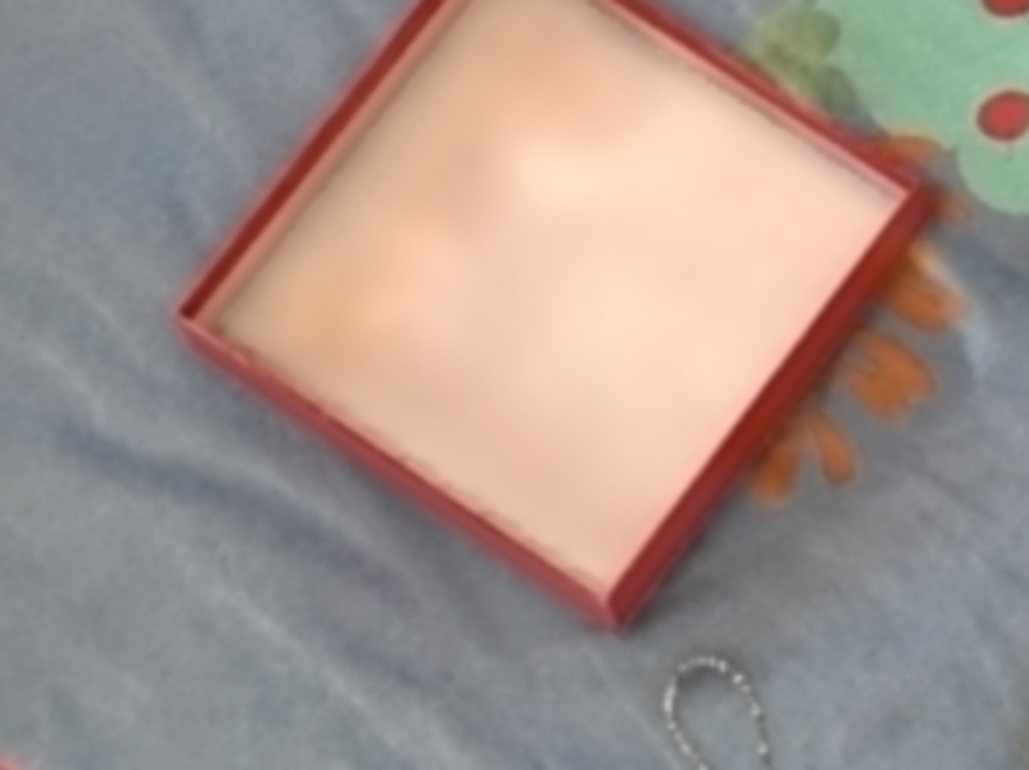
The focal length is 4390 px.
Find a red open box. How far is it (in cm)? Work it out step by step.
Location: (512, 225)
Edge pixels: (339, 101), (772, 426)
Size in pixels = √((772 - 339)² + (426 - 101)²) = 541 px
Real size ≈ 21.2 cm
Depth = focal length · real size / size in pixels = 4390 · 21.2 / 541 = 172.0 cm
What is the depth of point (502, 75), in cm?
171.2
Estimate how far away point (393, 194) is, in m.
1.700
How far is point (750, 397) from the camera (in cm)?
167.6
